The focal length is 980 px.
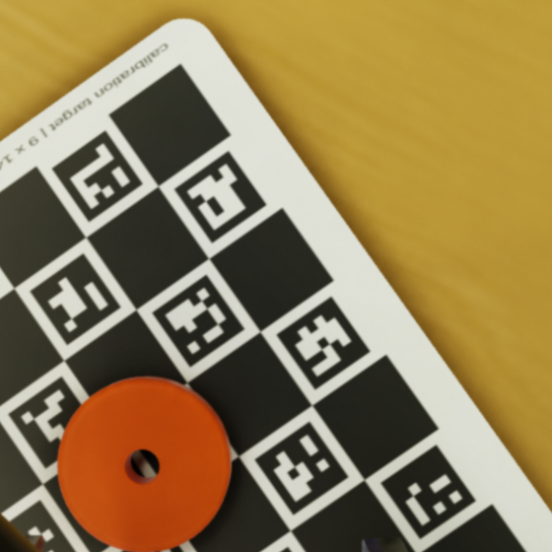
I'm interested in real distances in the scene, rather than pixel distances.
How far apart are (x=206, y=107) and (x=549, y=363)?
3.93 inches

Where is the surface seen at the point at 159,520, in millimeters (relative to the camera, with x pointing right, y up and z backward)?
(-25, -53, -211)

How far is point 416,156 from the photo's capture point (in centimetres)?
23.1

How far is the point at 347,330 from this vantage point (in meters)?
0.219

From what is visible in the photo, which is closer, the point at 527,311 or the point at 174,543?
the point at 174,543

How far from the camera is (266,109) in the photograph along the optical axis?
0.230 metres

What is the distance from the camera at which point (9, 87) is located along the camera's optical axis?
0.748 ft

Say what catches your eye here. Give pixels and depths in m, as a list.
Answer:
- orange disc (102, 510): 0.211 m

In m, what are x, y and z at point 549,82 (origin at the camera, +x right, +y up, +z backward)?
(0.064, 0.045, -0.231)

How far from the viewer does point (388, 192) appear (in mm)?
231

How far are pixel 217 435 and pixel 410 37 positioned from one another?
10.2 cm

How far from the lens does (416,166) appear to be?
23.1cm

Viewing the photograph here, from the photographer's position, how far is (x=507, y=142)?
0.760ft

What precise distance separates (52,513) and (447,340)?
9.9 centimetres

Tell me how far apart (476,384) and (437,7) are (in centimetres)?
8.9

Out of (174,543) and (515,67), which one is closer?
(174,543)

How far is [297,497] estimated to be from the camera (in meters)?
0.218
